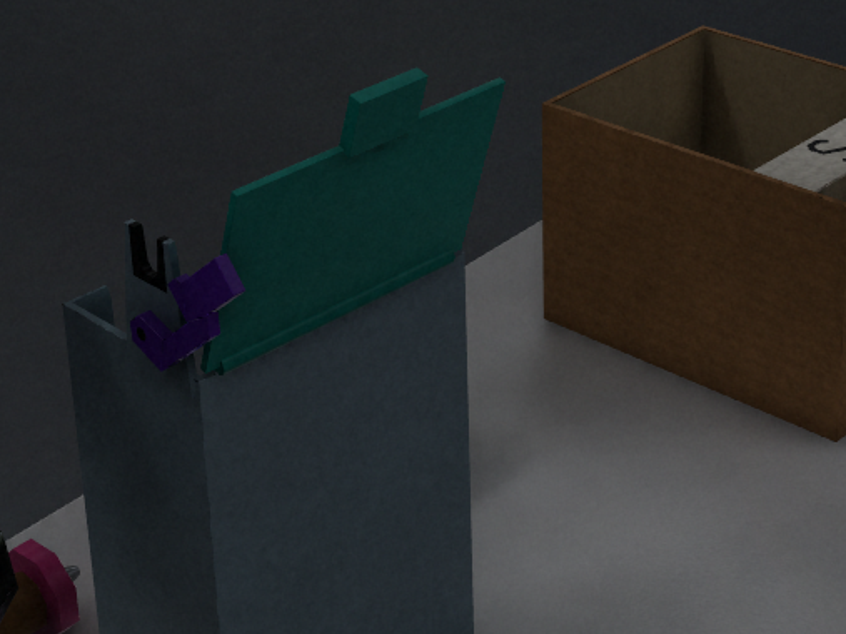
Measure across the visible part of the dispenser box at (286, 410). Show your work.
Physical span ≈ 17.8 cm
Edge pixels: (73, 410), (468, 410)
Apparent span = 468 - 73 = 395 px
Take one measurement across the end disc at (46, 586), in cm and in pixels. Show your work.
Physical span ≈ 4.9 cm
Edge pixels: (31, 538), (62, 632)
Apparent span = √((62 - 31)² + (632 - 538)²) = 99 px
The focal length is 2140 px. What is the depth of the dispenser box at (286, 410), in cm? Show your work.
Distance from the camera = focal length · physical span / apparent span = 2140 · 17.8 / 395 = 96.4 cm
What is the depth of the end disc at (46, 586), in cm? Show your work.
Distance from the camera = focal length · physical span / apparent span = 2140 · 4.9 / 99 = 105.9 cm
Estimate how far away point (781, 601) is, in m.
1.10
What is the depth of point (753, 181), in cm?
120.8
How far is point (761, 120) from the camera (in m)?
1.40
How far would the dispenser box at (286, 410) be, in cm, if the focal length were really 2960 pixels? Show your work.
Distance from the camera = focal length · physical span / apparent span = 2960 · 17.8 / 395 = 133.4 cm
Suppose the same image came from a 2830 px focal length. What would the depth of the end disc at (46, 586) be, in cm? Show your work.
Distance from the camera = focal length · physical span / apparent span = 2830 · 4.9 / 99 = 140.1 cm
